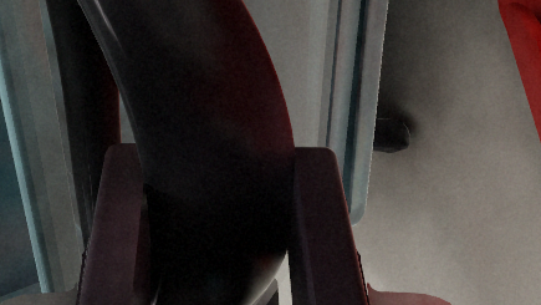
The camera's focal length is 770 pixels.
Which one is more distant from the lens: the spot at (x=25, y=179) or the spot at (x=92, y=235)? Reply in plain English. Out of the spot at (x=25, y=179) and the spot at (x=92, y=235), the one further from the camera is the spot at (x=25, y=179).
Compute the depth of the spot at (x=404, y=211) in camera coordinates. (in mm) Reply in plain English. The spot at (x=404, y=211) lies at roughly 347 millimeters from the camera.
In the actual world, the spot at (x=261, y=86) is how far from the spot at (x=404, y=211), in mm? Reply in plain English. Measured in 3D, the distance from the spot at (x=261, y=86) to the spot at (x=404, y=211) is 251 millimeters.
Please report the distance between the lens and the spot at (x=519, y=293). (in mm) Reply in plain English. The spot at (x=519, y=293) appears at a camera distance of 297 millimeters.
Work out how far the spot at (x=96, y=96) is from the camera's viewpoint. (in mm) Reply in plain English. From the lens, the spot at (x=96, y=96) is about 112 millimeters away.
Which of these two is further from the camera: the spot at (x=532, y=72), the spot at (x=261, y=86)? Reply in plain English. Between the spot at (x=532, y=72) and the spot at (x=261, y=86), the object deeper in the scene is the spot at (x=532, y=72).
